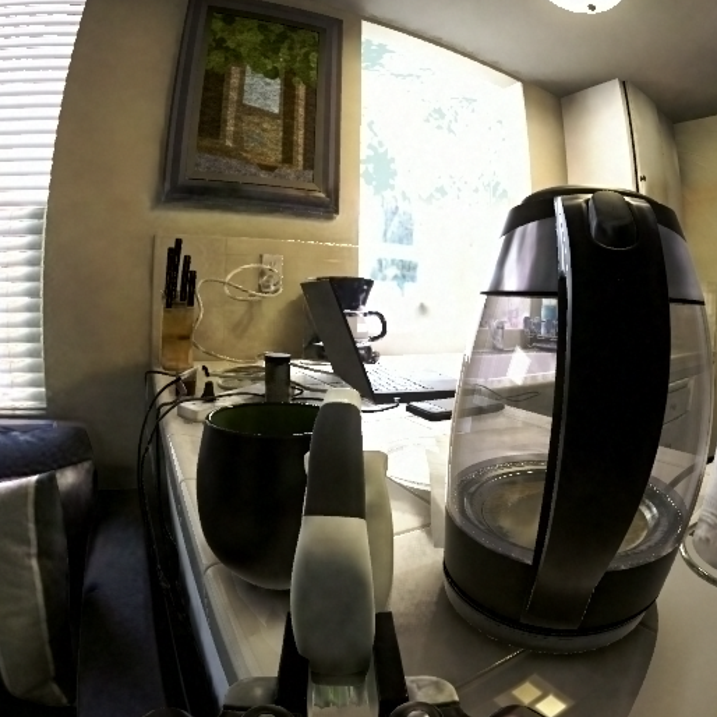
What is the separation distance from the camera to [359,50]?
1.300 metres

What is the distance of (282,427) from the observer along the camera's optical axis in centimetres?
31.4

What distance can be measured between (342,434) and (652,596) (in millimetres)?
204

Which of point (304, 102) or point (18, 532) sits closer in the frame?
point (18, 532)

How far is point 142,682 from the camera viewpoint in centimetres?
43.4

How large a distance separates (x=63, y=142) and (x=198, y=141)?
0.408 meters

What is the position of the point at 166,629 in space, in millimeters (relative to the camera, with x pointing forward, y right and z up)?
(562, -295, -439)

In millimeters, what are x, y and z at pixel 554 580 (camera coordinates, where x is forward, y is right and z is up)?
(158, 83, -95)

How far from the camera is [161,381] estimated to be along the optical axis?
854 mm

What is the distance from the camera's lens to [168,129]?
1053mm

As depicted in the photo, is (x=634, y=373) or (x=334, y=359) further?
(x=334, y=359)

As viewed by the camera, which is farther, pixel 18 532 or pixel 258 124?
pixel 258 124

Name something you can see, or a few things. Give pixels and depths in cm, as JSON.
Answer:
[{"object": "small dark jar", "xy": [274, 366], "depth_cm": 69.4}, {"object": "black laptop", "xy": [343, 349], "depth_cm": 83.4}, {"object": "glass electric kettle", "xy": [583, 303], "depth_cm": 11.6}]

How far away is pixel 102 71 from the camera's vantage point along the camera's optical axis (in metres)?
0.936

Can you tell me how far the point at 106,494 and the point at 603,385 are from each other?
3.960ft

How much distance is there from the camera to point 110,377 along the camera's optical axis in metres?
1.097

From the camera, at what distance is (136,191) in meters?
1.056

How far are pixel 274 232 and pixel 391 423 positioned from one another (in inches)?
32.46
